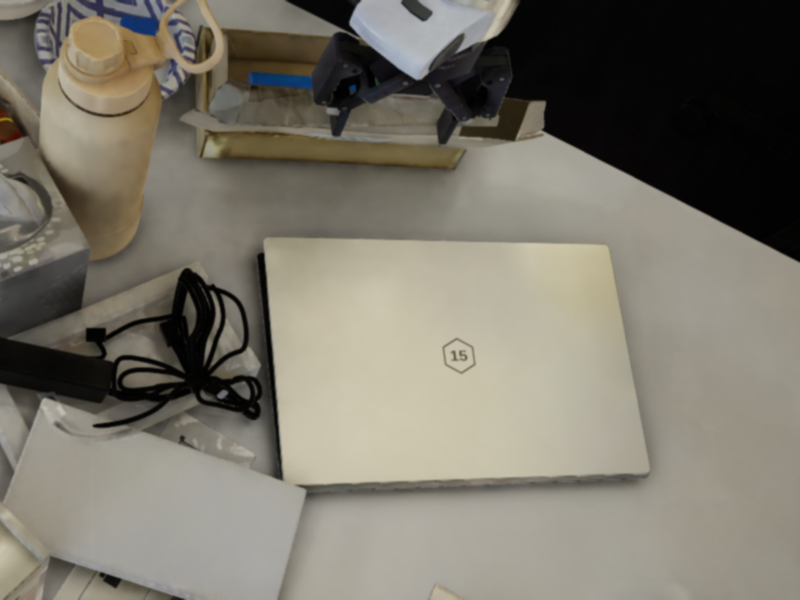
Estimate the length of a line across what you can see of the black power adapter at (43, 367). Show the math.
True size ≈ 3.8 cm
Edges: (39, 391), (48, 347)
Apparent size = √((48 − 39)² + (391 − 347)²) = 45 px
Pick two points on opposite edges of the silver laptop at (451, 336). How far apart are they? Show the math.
True size ≈ 22.9 cm
Edges: (448, 240), (458, 486)
Apparent size = √((458 − 448)² + (486 − 240)²) = 246 px
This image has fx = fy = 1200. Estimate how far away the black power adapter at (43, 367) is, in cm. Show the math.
Depth = focal length × true size ÷ apparent size = 1200 × 3.8 ÷ 45 = 101.3 cm
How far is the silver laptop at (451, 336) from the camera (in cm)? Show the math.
Depth = focal length × true size ÷ apparent size = 1200 × 22.9 ÷ 246 = 111.7 cm
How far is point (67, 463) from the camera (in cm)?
92.7
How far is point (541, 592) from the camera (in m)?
1.019
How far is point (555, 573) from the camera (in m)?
1.030
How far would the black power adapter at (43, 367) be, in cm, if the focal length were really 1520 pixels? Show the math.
Depth = focal length × true size ÷ apparent size = 1520 × 3.8 ÷ 45 = 128.4 cm
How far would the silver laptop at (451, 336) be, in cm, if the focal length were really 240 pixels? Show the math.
Depth = focal length × true size ÷ apparent size = 240 × 22.9 ÷ 246 = 22.3 cm
